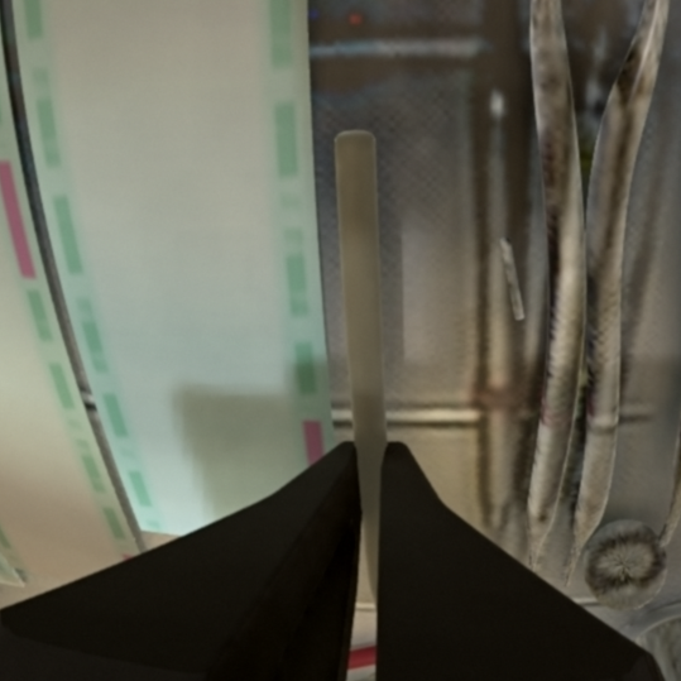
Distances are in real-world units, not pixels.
From pixel (129,495) to pixel (620,536) it is 0.110 m.
In camera coordinates, pixel (241,85) has a depth of 0.093 m.
Pixel (312,650) has a depth from the camera of 0.092 m.
The distance from the camera to the beige dental probe at pixel (359,211) is 0.084 m.
Of the slender metal instrument at pixel (559,358) and pixel (182,418), the shallower in depth is the slender metal instrument at pixel (559,358).
The distance from the camera to pixel (574,325) is 0.104 m.
